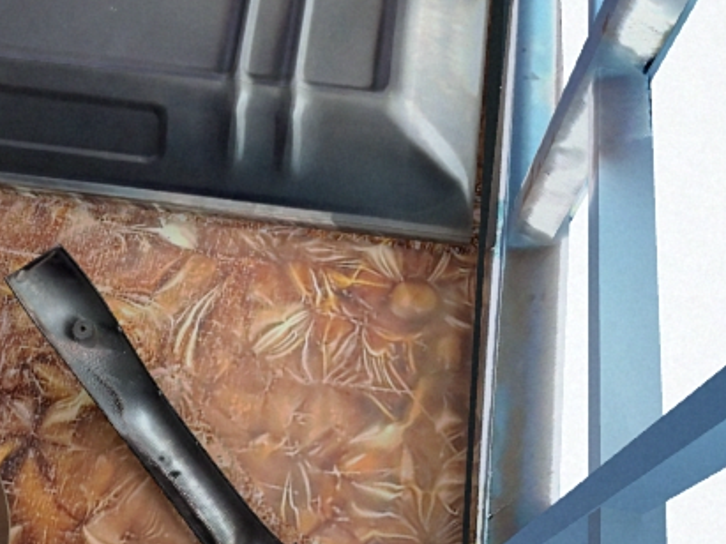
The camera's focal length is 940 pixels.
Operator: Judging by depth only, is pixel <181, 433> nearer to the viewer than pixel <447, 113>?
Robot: Yep
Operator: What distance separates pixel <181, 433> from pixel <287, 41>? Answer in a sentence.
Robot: Pixel <181, 433> and pixel <287, 41> sit about 25.0 centimeters from each other.
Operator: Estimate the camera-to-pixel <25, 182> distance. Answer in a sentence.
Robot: The estimated depth of pixel <25, 182> from the camera is 57.8 centimeters.
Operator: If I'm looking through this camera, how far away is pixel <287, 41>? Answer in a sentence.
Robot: Pixel <287, 41> sits 59.0 centimeters from the camera.
